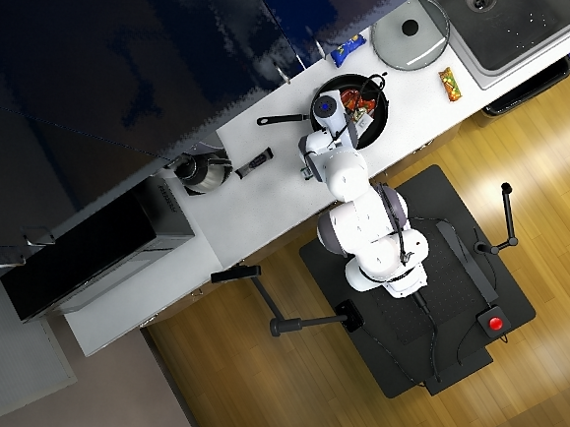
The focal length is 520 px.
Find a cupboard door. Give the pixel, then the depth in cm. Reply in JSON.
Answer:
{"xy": [32, 164], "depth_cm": 104.5}

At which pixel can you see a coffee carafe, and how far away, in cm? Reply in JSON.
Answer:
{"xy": [204, 172], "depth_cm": 184.1}

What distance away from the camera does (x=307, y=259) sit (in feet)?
6.429

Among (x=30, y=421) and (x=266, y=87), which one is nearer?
(x=266, y=87)

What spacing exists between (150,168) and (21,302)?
78.3 cm

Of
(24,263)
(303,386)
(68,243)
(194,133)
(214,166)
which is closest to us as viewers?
(194,133)

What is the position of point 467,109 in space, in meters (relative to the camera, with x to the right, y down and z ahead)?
(0.638, -0.364, 1.797)

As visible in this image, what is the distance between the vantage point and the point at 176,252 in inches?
79.66

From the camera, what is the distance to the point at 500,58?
1.895 m

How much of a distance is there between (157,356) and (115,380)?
1.364 ft

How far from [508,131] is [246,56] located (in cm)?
189.4

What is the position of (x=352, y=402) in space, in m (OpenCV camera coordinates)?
(0.353, 0.983, 2.697)

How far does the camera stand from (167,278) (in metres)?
2.027

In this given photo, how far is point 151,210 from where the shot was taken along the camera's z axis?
176.2 cm

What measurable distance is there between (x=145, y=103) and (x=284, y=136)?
926 mm

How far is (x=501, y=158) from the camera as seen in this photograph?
8.441ft

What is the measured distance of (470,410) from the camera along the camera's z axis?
2.565 metres

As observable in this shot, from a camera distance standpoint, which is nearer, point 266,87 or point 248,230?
point 266,87

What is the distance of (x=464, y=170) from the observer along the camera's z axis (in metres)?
2.612
